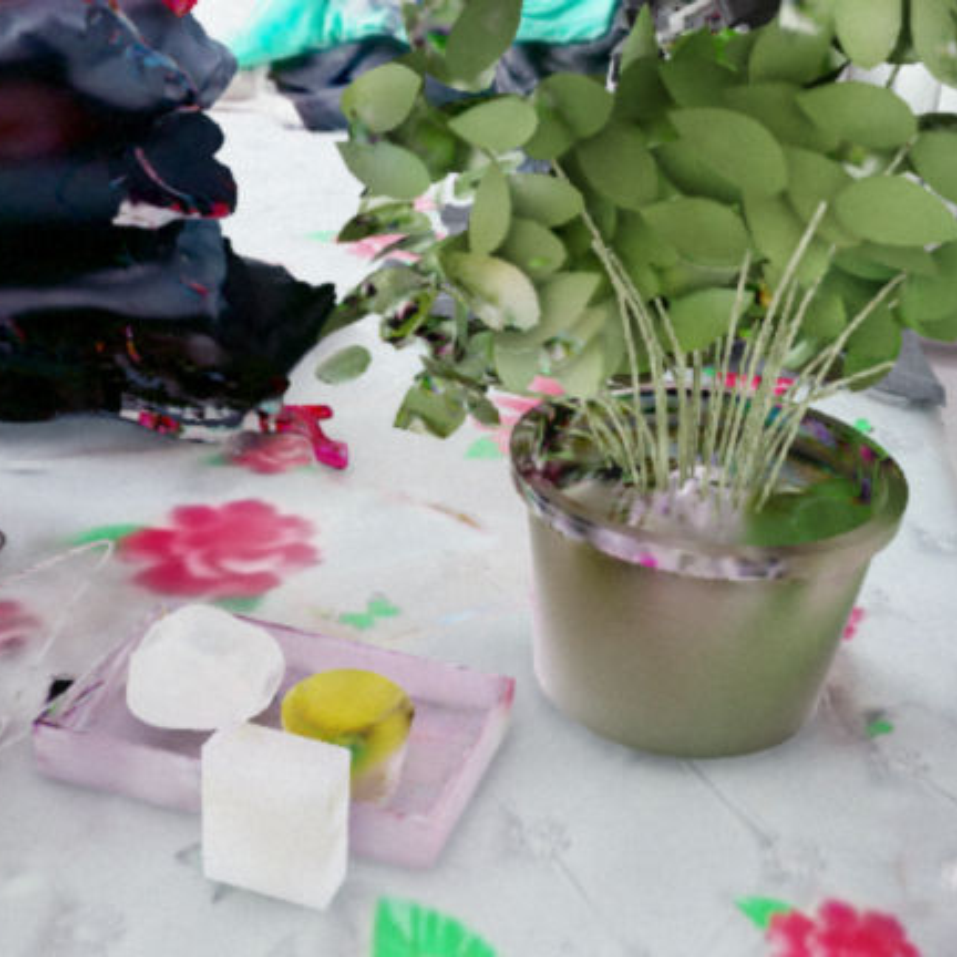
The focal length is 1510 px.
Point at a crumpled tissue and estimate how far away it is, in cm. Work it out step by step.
Location: (220, 681)
Edges: (129, 666), (285, 666)
Size in pixels = 285 - 129 = 156 px
True size: about 7.8 cm
Distance from the camera = focal length * true size / size in pixels = 1510 * 7.8 / 156 = 75.5 cm
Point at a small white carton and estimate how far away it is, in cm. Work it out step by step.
Location: (253, 818)
Edges: (202, 795), (347, 832)
Size in pixels = sqrt((347 - 202)^2 + (832 - 795)^2) = 150 px
True size: about 6.6 cm
Distance from the camera = focal length * true size / size in pixels = 1510 * 6.6 / 150 = 66.4 cm
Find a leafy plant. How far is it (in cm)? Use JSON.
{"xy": [672, 594], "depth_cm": 73.7}
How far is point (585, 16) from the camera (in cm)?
202.2
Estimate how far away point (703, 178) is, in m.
0.714
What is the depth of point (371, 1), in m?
2.049
